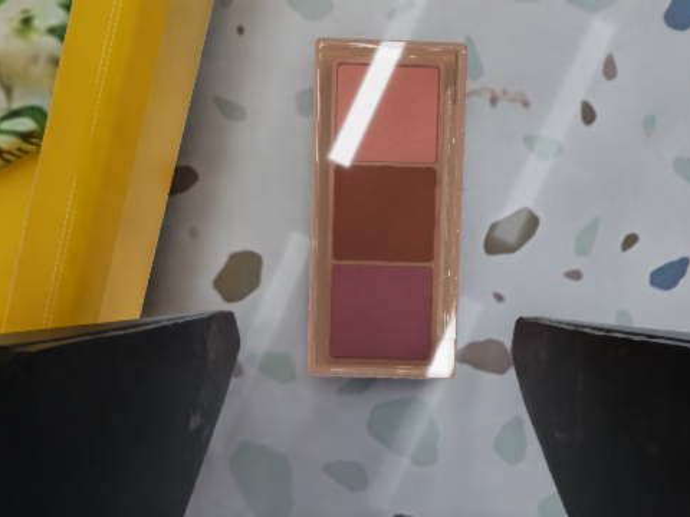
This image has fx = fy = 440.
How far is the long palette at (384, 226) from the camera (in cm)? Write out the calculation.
Real size ~ 10.3 cm
Edges: (379, 377), (391, 40)
Size in pixels = sqrt((391 - 379)**2 + (377 - 40)**2) = 337 px
Distance = focal length * real size / size in pixels = 440 * 10.3 / 337 = 13.4 cm
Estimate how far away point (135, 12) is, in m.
0.079
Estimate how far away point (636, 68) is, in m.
0.144
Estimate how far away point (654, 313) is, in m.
0.148
